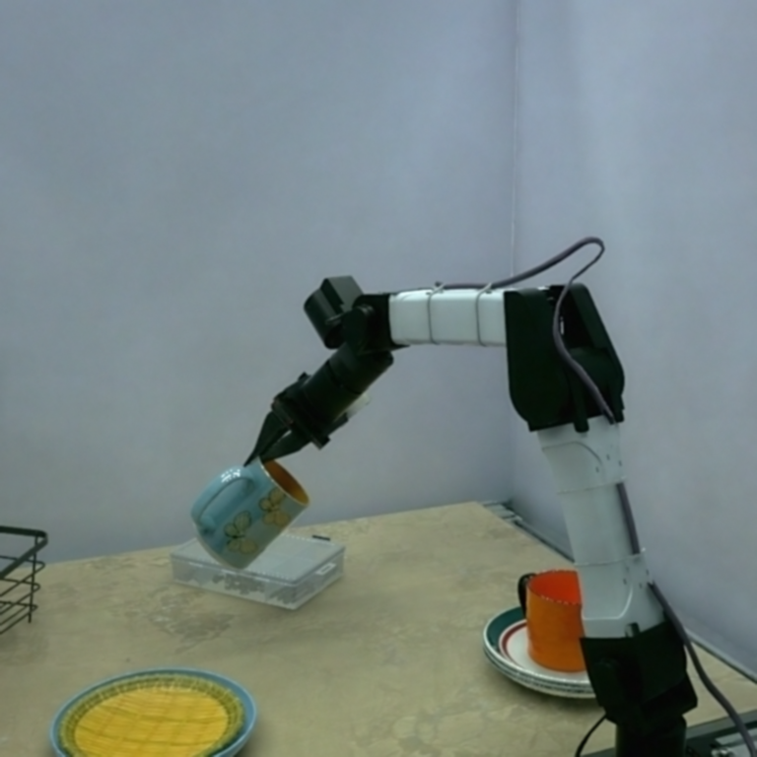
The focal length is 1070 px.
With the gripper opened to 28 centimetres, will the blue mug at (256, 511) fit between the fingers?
yes
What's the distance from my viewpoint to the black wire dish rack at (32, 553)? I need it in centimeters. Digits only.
125
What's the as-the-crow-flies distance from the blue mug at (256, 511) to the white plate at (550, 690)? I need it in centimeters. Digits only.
37
